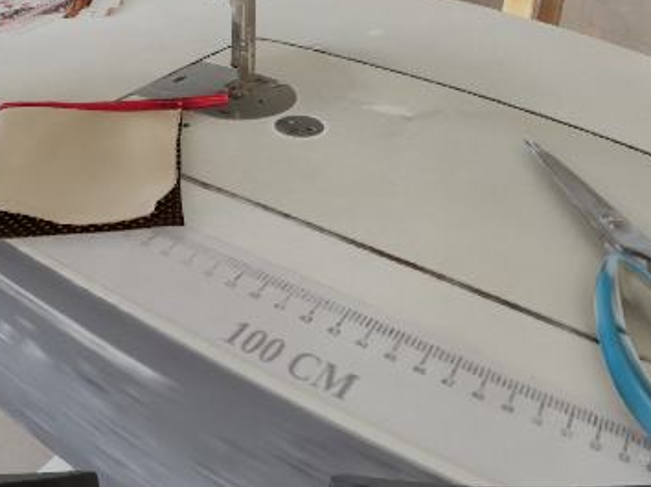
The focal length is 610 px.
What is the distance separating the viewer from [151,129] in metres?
0.283

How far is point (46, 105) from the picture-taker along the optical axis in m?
0.288

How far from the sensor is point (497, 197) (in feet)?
0.873

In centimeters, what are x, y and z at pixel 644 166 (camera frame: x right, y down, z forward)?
(18.2, -4.3, 31.0)

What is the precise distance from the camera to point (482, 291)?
8.46 inches

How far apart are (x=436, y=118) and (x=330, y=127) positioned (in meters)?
0.064

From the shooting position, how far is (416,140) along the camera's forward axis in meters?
0.303

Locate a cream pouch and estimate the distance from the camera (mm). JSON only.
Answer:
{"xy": [11, 184], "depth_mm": 224}

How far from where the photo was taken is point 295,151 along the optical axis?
28.3 cm

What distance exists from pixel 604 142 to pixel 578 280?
0.467ft

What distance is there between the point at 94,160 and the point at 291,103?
119 mm

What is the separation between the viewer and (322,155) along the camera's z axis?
28.2cm

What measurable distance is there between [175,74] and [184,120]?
0.217 feet

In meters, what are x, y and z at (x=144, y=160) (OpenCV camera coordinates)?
(-0.080, -0.037, 0.258)

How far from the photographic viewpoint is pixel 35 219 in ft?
0.732
